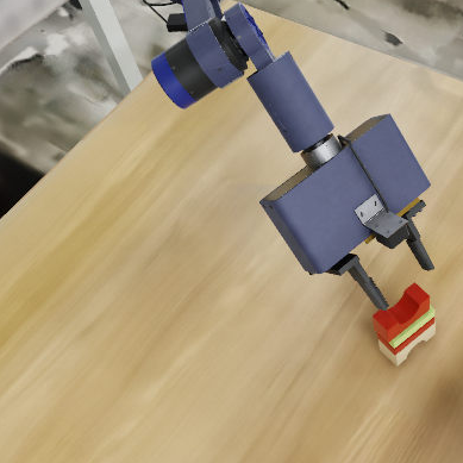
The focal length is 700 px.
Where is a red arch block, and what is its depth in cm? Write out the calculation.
Position in the image: (418, 301)
Endpoints: (377, 332), (425, 292)
Apparent span = √((425 - 377)² + (332 - 292)²) = 62 px
Real span ≈ 6.6 cm
Distance from the camera = focal length × real span / apparent span = 700 × 6.6 / 62 = 74.5 cm
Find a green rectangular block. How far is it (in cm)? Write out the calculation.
Position in the image: (395, 344)
Endpoints: (392, 346), (434, 308)
Apparent span = √((434 - 392)² + (346 - 308)²) = 57 px
Real span ≈ 6.2 cm
Distance from the camera = focal length × real span / apparent span = 700 × 6.2 / 57 = 76.1 cm
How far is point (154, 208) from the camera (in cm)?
97.5
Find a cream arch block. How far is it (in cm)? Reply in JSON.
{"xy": [424, 337], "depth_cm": 79.0}
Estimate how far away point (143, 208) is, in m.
0.978
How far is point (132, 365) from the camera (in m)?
0.844
